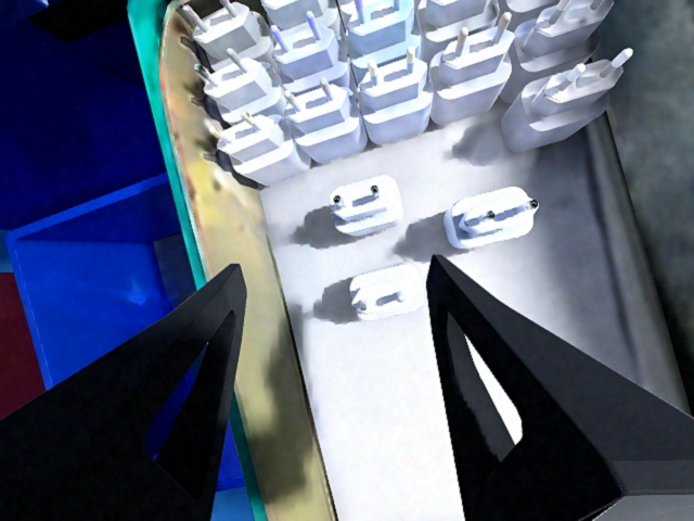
the white charger plug at (369, 203) observed depth - 18.3 centimeters
depth of the packed charger at (317, 123) - 19.5 centimeters
front-most of the point at (12, 92), the point at (650, 5) - the point at (650, 5)
